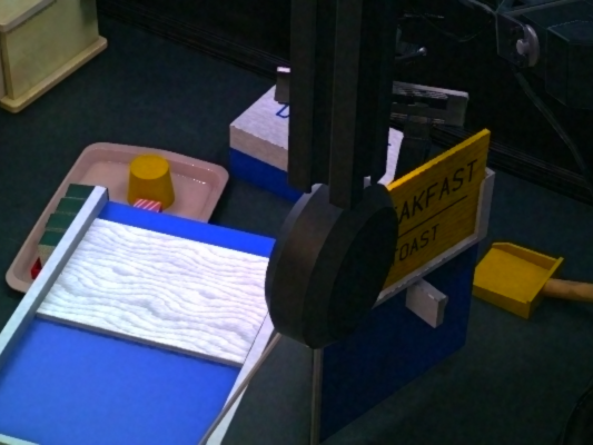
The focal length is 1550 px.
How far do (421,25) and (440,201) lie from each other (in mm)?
397

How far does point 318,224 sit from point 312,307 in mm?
22

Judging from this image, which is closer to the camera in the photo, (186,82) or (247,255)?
(247,255)

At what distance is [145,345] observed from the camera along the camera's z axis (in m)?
1.016

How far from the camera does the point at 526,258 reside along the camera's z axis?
1425 mm

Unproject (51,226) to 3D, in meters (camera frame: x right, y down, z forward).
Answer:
(-0.219, 0.003, 1.386)

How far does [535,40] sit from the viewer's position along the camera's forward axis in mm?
934

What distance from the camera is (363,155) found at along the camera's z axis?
39.5cm

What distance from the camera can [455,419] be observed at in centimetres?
128.5

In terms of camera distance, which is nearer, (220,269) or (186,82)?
(220,269)

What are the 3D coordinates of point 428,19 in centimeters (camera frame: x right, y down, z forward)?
(9.8, -15.0, 114.4)

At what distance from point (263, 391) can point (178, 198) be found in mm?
488

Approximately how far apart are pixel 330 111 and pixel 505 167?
3.765ft

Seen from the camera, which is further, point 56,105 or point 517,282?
point 56,105

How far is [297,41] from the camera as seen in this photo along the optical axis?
0.378m

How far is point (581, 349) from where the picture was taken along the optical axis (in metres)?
1.348

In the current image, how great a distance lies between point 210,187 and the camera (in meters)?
1.498
